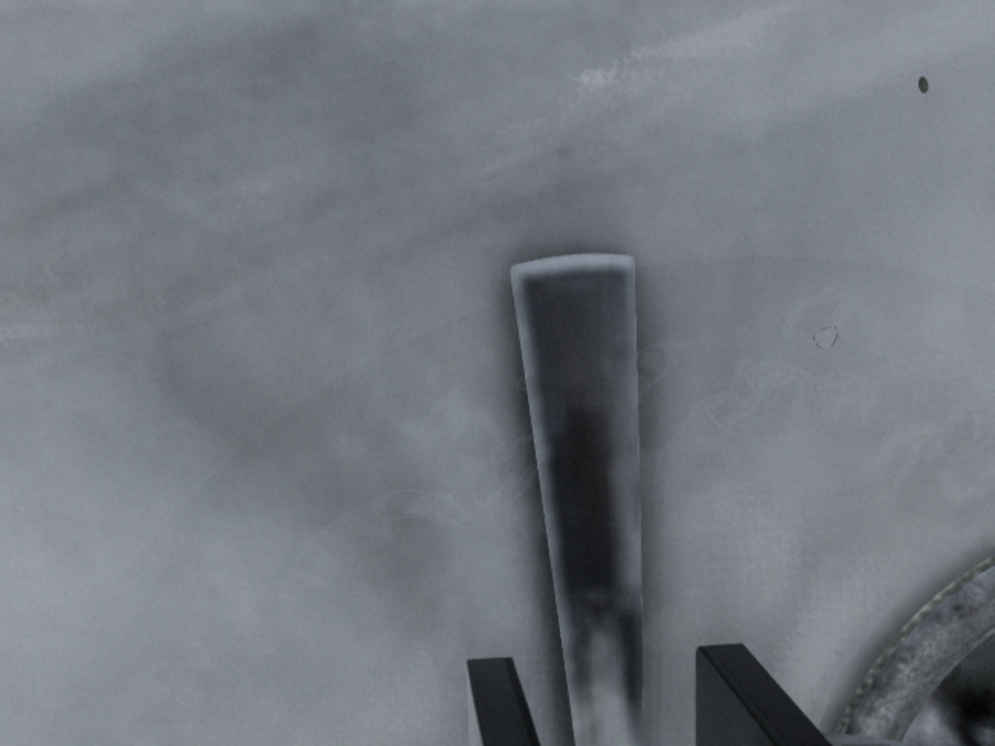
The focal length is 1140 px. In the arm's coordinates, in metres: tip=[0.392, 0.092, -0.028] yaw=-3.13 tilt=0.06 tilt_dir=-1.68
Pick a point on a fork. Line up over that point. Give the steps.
Fork: at (583, 360)
Where the gripper would land: (585, 686)
Offset right in the image ≈ 0.003 m
Offset up in the image ≈ 0.052 m
Image right, in the arm's axes = (cos(yaw), sin(yaw)) = (cos(-3.13), sin(-3.13)) = (-1.000, -0.012)
Image up, in the arm's axes = (-sin(yaw), cos(yaw)) = (0.012, -1.000)
Move = offset right × image right + offset up × image up = 0.003 × (-1.000, -0.012) + 0.052 × (0.012, -1.000) = (-0.002, -0.052) m
Goal = tip + move = (0.392, 0.092) + (-0.002, -0.052) = (0.390, 0.040) m
Length of the move = √((-0.002)² + (-0.052)²) = 0.052 m
Lined up already (within 0.02 m)? 0.052 ≥ 0.02, so no
